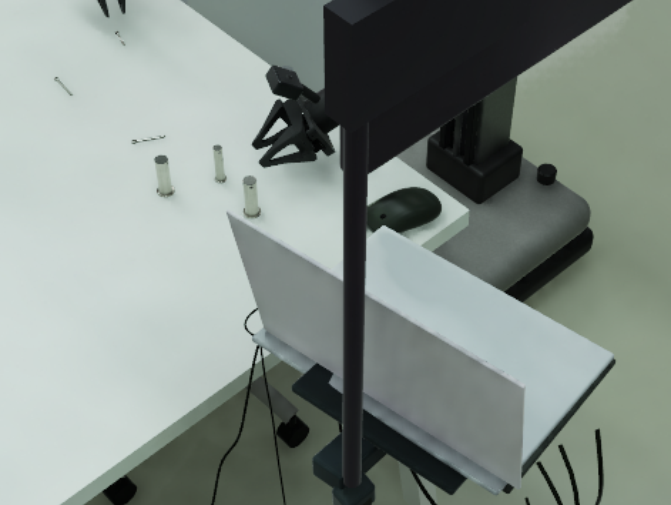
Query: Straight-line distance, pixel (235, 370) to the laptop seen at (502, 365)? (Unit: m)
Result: 0.38 m
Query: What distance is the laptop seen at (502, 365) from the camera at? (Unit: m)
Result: 1.43 m
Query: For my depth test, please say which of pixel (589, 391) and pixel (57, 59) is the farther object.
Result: Pixel (57, 59)
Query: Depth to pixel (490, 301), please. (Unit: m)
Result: 1.50 m
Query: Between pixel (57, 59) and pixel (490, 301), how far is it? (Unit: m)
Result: 0.92 m
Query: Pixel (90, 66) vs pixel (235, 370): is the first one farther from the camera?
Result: Yes
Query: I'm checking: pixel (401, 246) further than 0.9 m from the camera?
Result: Yes
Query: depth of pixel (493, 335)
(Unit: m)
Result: 1.46 m
